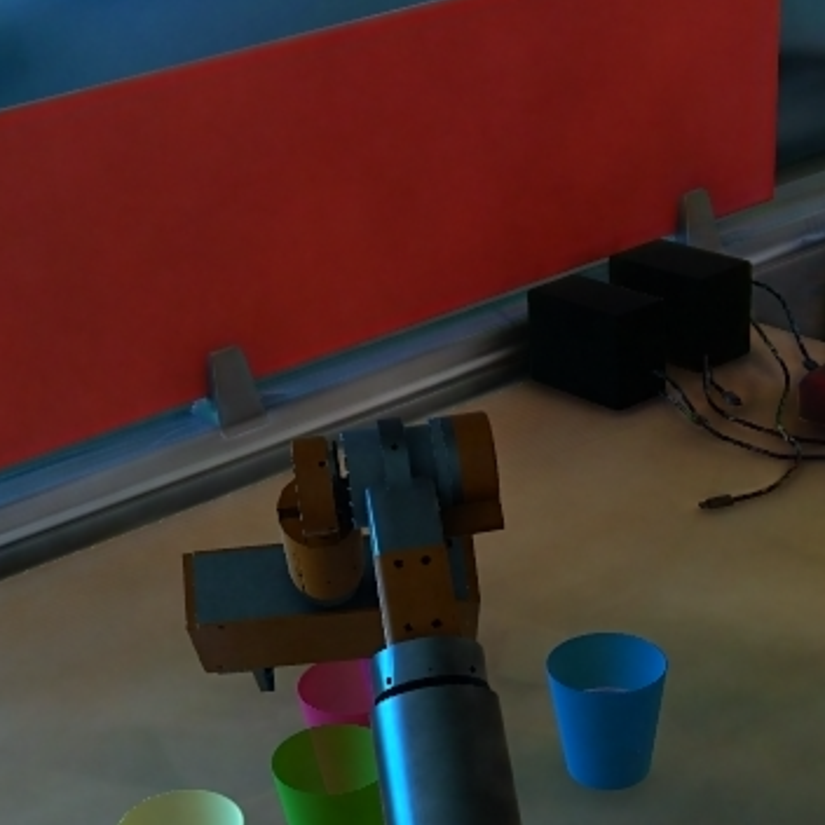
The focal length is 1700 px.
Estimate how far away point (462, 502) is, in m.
0.775
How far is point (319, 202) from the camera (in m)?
1.596
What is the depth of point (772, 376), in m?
1.667
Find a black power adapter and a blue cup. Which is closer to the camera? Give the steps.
Black power adapter: at (584, 350), depth ≈ 164.3 cm
Blue cup: at (594, 713), depth ≈ 107.5 cm
Depths: 107.5 < 164.3
Closer: blue cup
